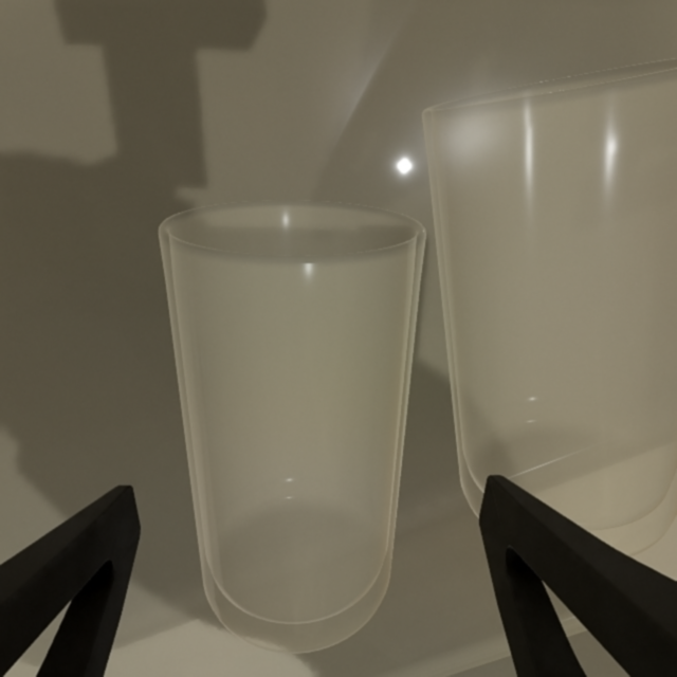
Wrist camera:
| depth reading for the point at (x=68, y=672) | 8 cm |
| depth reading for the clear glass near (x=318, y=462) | 11 cm |
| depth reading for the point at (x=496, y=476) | 10 cm |
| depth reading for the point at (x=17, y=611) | 7 cm |
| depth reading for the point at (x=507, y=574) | 10 cm |
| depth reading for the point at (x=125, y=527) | 10 cm |
